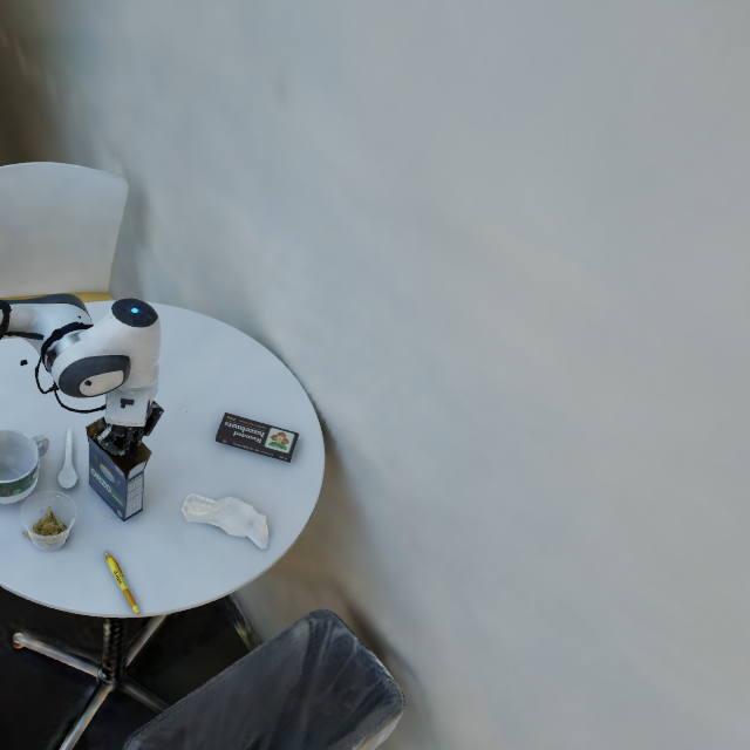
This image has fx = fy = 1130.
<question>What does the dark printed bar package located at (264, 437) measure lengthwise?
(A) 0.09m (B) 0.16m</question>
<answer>B</answer>
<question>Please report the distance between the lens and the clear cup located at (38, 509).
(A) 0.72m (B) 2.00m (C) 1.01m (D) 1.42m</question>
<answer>B</answer>
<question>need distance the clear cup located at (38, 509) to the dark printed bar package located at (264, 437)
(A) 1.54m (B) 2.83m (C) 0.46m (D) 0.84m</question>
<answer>C</answer>
